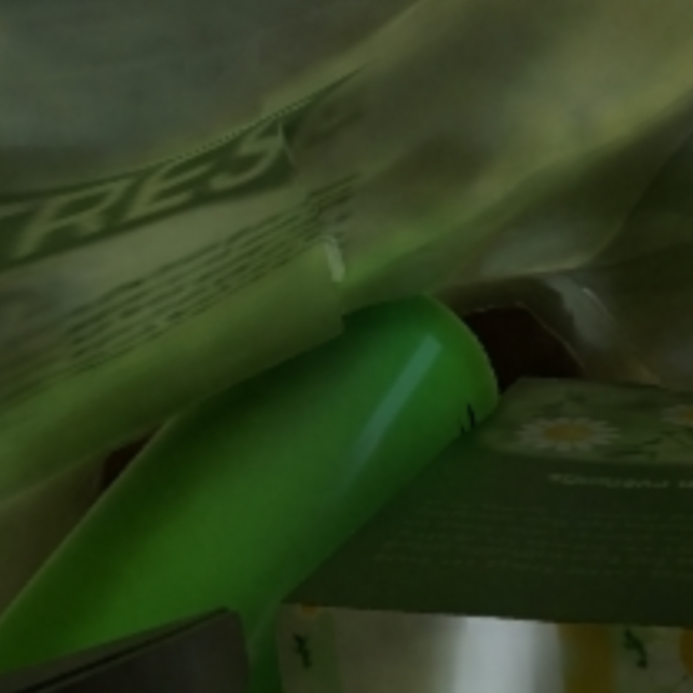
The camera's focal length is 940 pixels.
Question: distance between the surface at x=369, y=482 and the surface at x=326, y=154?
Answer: roughly 79 mm

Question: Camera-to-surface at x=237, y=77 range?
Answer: roughly 68 mm

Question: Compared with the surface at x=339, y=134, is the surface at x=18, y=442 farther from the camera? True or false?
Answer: true

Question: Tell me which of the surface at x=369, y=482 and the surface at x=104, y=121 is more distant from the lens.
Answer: the surface at x=369, y=482

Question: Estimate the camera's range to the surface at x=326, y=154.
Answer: roughly 111 mm

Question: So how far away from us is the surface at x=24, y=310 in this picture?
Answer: roughly 104 mm

